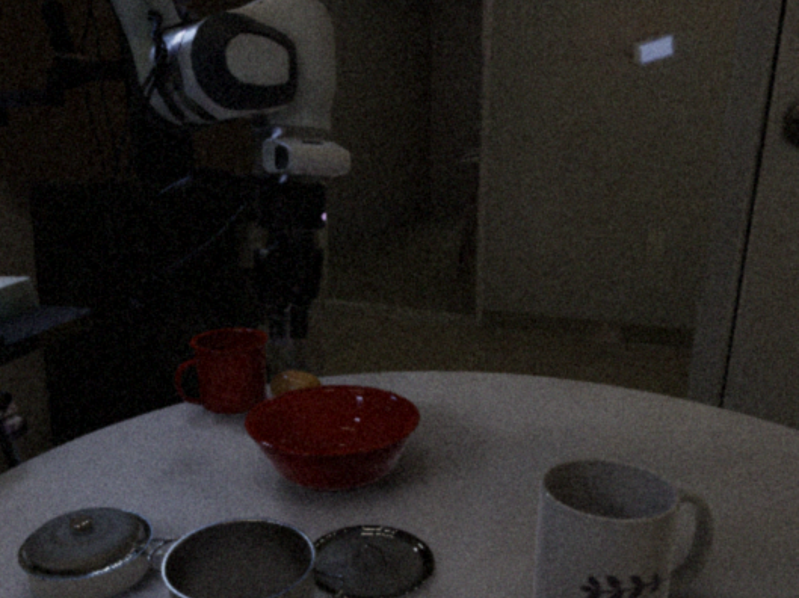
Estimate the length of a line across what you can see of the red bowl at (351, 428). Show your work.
Real span ≈ 13.8 cm
Opposite edges: (252, 438), (408, 438)
Span in the image = 408 - 252 = 156 px
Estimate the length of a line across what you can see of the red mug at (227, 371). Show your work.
Real span ≈ 10.1 cm
Opposite edges: (176, 370), (265, 372)
Span in the image = sqrt((265 - 176)^2 + (372 - 370)^2) = 89 px
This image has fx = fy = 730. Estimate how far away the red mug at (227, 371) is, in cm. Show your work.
Distance = focal length * real span / span in the image = 730 * 10.1 / 89 = 82.8 cm
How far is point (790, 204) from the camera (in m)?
1.403
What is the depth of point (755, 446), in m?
0.709
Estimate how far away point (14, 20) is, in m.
1.768
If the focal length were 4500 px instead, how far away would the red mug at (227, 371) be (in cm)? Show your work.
Distance = focal length * real span / span in the image = 4500 * 10.1 / 89 = 510.7 cm
